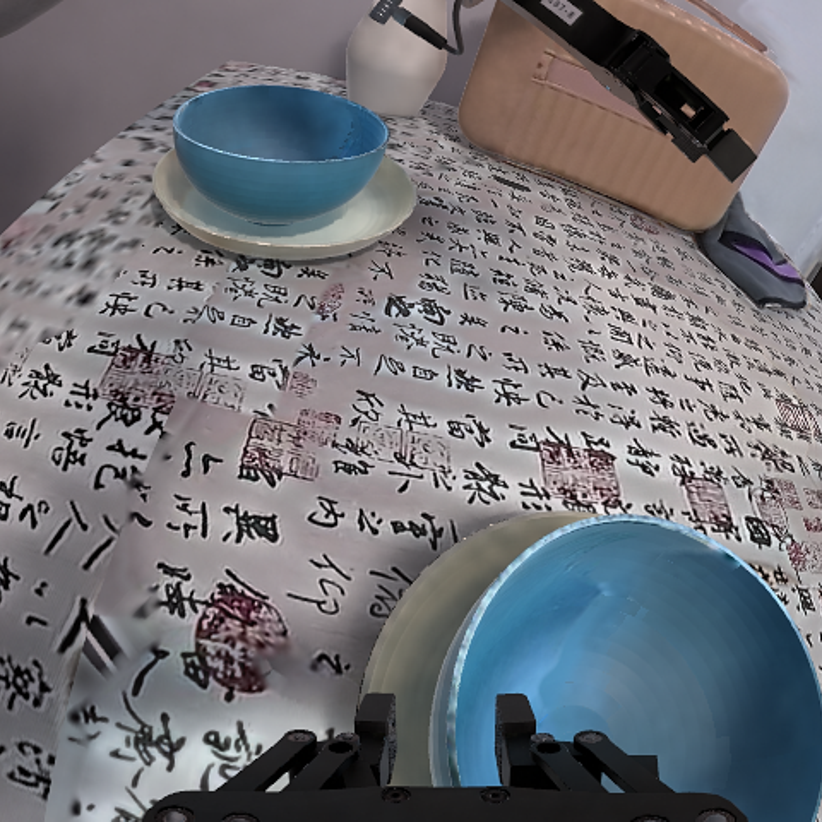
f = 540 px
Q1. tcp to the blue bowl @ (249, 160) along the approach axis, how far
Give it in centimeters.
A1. 11.6cm

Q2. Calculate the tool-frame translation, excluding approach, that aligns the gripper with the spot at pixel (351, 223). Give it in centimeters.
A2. 7.2cm to the left and 25.2cm up

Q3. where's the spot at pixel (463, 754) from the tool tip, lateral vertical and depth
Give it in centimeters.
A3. 0.6cm to the right, 3.2cm down and 4.3cm forward

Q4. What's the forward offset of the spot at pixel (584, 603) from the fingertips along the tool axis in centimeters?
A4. 8.5cm

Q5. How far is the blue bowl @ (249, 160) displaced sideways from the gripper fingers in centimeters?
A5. 11.2cm to the left

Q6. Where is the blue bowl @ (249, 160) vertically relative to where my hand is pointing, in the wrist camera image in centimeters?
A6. 23.9cm up

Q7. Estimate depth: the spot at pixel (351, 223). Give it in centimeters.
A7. 38.1cm

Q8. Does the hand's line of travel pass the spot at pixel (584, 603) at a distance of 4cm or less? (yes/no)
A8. no

